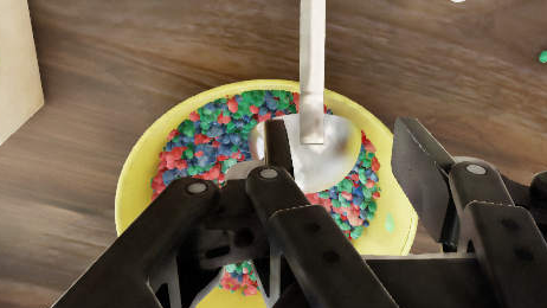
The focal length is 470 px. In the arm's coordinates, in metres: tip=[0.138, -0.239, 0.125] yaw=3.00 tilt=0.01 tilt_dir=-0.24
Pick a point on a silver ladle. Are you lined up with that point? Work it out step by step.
Silver ladle: at (316, 143)
Going straight down, the gripper lands at: (311, 73)
Offset right in the image ≈ 0.003 m
Offset up in the image ≈ -0.033 m
Image right, in the arm's axes = (cos(yaw), sin(yaw)) = (cos(3.00), sin(3.00)) = (-0.990, 0.141)
Image up, in the arm's axes = (-sin(yaw), cos(yaw)) = (-0.141, -0.990)
Move = offset right · image right + offset up · image up = 0.003 · (-0.990, 0.141) + (-0.033) · (-0.141, -0.990) = (0.002, 0.033) m
Goal = tip + move = (0.138, -0.239) + (0.002, 0.033) = (0.140, -0.206) m
Length of the move = √(0.002² + 0.033²) = 0.033 m
Lined up (within 0.02 m)? 0.033 ≥ 0.02, so no
